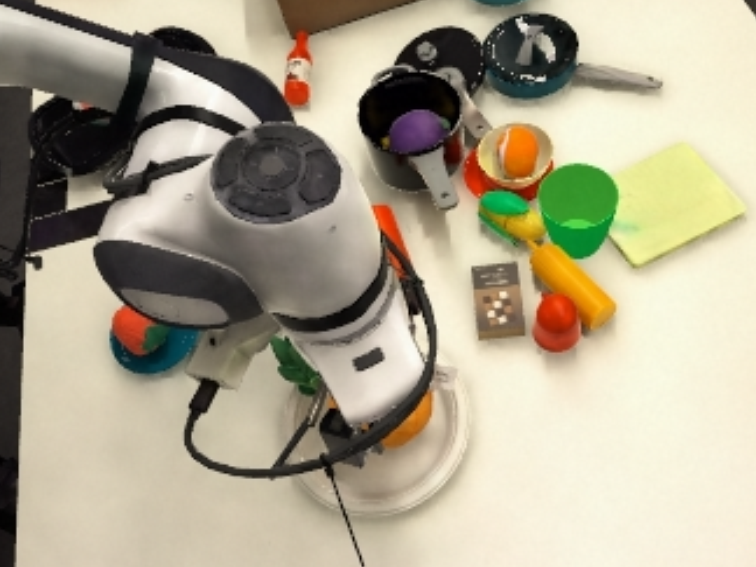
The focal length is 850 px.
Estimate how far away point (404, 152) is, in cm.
88.8
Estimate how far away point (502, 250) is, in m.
0.899
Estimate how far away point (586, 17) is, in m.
1.067
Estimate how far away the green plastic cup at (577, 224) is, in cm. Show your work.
Real size ≈ 9.6 cm
Edge pixels: (577, 163), (577, 259)
Size in the image = 259 − 163 = 96 px
Distance from the camera = focal length × real size ÷ size in the image = 850 × 9.6 ÷ 96 = 85.0 cm
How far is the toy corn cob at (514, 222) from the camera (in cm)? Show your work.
Real size ≈ 7.3 cm
Edge pixels: (483, 194), (535, 240)
Size in the image = √((535 − 483)² + (240 − 194)²) = 69 px
Distance from the camera = focal length × real size ÷ size in the image = 850 × 7.3 ÷ 69 = 89.9 cm
